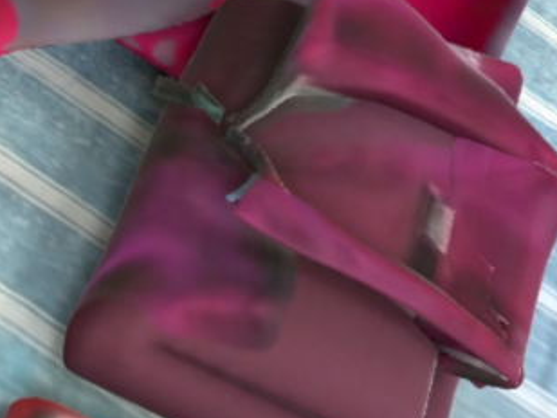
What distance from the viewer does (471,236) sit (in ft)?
2.999

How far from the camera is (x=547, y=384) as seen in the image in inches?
39.75

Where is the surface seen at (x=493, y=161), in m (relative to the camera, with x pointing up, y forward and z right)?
(0.025, 0.937, 0.113)

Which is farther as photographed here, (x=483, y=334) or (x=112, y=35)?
(x=112, y=35)

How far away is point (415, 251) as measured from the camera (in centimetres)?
89.7

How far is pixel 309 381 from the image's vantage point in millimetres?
834

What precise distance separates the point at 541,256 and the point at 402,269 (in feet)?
0.342

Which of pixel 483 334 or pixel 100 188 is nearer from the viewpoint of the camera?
pixel 483 334

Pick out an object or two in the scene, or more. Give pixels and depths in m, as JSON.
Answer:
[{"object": "folded maroon jacket", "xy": [307, 301], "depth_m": 0.850}]

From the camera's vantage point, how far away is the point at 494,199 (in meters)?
0.927

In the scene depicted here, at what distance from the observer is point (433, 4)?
1115 mm

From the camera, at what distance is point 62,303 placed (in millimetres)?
884

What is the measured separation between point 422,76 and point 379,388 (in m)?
0.179

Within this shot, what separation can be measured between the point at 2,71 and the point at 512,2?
34.6 centimetres

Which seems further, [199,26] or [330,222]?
[199,26]

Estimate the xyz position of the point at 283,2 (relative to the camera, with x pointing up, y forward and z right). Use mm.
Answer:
(112, 975, 3)

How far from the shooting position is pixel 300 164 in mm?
896

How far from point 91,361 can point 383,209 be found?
0.168m
